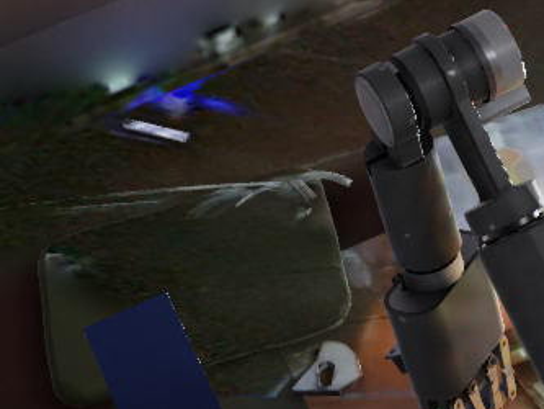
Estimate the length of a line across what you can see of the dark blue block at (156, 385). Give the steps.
Actual size ≈ 7.3 cm
Edges: (114, 404), (201, 366)
Size in pixels = √((201 - 114)² + (404 - 366)²) = 95 px
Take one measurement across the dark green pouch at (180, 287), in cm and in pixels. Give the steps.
Actual size ≈ 28.4 cm
Edges: (42, 307), (342, 264)
Size in pixels = √((342 - 42)² + (307 - 264)²) = 303 px
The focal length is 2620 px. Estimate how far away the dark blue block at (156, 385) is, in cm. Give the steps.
Distance = focal length × actual size / size in pixels = 2620 × 7.3 / 95 = 201.3 cm
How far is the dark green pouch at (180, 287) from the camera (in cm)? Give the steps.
Distance = focal length × actual size / size in pixels = 2620 × 28.4 / 303 = 245.6 cm
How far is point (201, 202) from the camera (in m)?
2.468
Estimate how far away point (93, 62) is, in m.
2.640
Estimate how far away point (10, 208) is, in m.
2.505
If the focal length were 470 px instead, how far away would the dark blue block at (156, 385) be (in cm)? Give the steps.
Distance = focal length × actual size / size in pixels = 470 × 7.3 / 95 = 36.1 cm
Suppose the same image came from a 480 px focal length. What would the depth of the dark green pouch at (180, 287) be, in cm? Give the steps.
Distance = focal length × actual size / size in pixels = 480 × 28.4 / 303 = 45.0 cm
